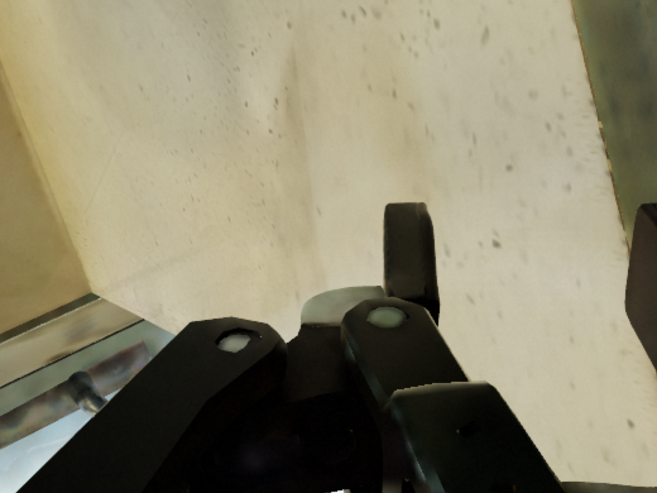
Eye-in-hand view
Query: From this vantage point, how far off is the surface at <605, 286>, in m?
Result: 0.272 m
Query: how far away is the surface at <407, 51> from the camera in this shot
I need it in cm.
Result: 30.7 cm
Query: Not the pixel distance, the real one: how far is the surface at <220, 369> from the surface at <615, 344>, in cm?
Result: 19.2 cm
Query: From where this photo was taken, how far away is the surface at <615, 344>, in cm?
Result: 27.8 cm
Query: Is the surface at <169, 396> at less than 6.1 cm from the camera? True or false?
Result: False
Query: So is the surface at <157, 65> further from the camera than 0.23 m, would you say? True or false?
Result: True
